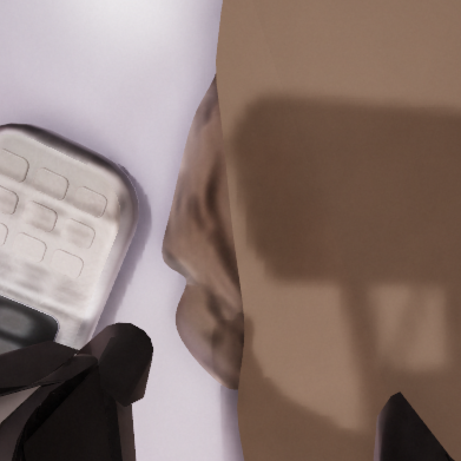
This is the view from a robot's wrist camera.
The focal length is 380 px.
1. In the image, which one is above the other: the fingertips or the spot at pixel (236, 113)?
the spot at pixel (236, 113)
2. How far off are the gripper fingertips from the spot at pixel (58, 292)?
about 0.072 m
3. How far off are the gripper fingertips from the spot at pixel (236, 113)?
about 0.076 m
